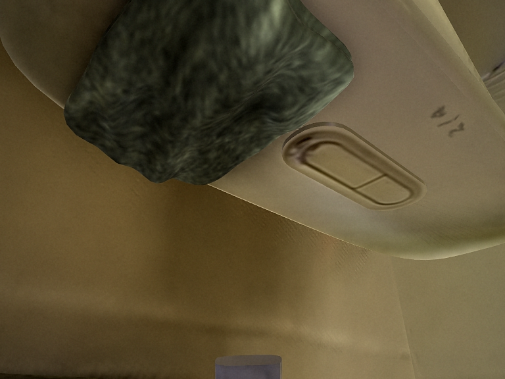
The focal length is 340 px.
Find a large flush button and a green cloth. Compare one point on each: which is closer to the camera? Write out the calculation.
Large flush button: pixel (330, 161), depth ~ 20.4 cm
Green cloth: pixel (194, 55), depth ~ 12.8 cm
Compare the depths: 12.8 < 20.4
Closer: green cloth
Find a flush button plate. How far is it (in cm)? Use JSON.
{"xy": [352, 143], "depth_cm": 18.9}
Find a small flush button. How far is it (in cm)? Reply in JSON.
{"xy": [380, 186], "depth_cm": 22.6}
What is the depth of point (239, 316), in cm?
35.7
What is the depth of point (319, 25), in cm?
12.7
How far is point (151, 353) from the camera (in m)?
0.28
